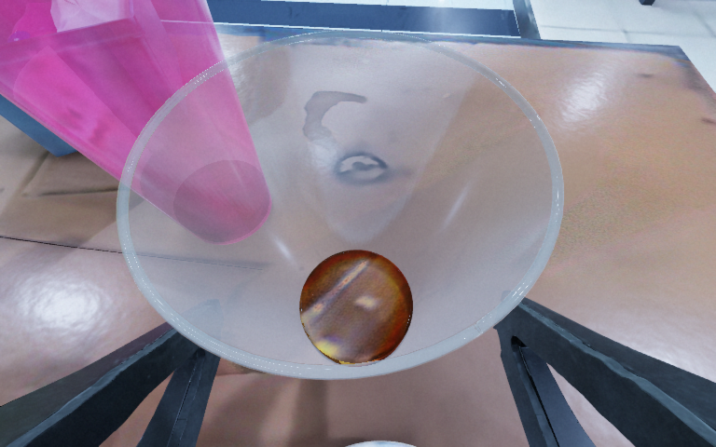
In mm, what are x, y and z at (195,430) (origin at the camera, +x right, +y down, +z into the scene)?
(-44, 57, 81)

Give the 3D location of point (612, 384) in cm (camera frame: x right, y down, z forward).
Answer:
(4.5, 2.9, 5.3)

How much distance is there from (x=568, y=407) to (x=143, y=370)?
0.102 m

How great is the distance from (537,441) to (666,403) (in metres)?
0.043

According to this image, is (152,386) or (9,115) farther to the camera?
(9,115)

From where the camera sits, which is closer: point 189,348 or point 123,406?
point 123,406

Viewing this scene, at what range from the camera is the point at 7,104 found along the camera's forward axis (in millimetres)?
205

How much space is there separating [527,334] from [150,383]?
0.091m

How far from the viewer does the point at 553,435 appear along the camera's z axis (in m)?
0.073

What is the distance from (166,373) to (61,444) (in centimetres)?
2.4

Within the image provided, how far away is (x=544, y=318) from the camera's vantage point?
0.241ft

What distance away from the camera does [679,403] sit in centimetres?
4.4

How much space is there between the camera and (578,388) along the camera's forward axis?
0.061m

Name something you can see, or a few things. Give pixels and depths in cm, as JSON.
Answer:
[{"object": "clear cup", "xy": [432, 205], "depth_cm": 11.4}]

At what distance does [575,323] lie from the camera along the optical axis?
71 millimetres

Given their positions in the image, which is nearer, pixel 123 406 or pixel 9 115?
pixel 123 406

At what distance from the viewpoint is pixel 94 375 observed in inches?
2.23

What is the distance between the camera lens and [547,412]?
0.076 m
